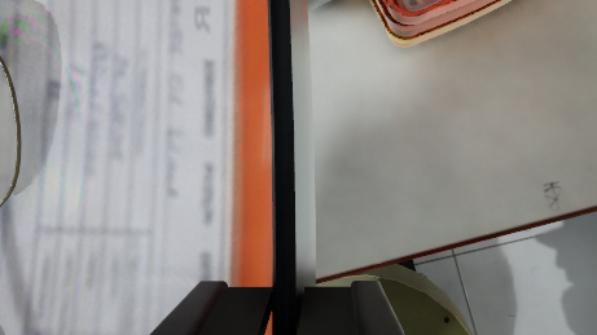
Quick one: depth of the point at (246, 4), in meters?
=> 0.094
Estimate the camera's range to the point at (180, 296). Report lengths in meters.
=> 0.099
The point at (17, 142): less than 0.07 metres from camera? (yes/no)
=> No
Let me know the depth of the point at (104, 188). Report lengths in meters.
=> 0.106
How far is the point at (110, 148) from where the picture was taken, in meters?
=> 0.106
